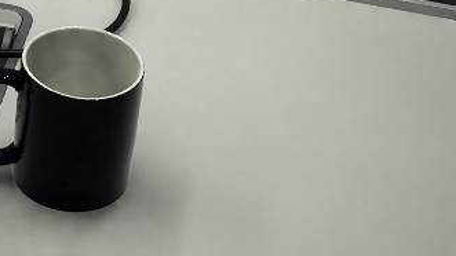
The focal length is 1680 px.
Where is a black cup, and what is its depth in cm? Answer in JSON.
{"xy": [80, 171], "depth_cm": 110.7}
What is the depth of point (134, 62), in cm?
112.6
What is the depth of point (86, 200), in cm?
112.3
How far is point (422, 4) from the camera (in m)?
1.37
